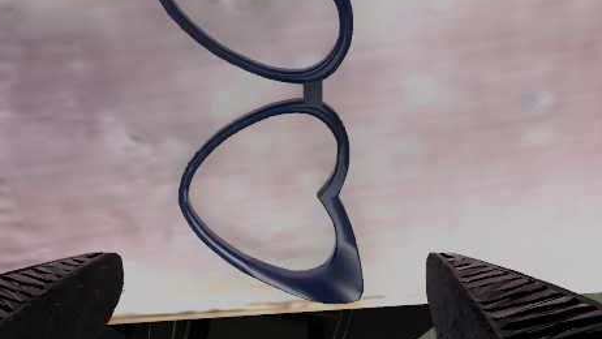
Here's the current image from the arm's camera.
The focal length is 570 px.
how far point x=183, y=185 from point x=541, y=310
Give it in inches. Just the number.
4.9
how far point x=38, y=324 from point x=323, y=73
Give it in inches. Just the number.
4.2
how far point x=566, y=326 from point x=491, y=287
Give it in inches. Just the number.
0.7
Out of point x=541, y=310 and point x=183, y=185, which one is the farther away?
point x=183, y=185
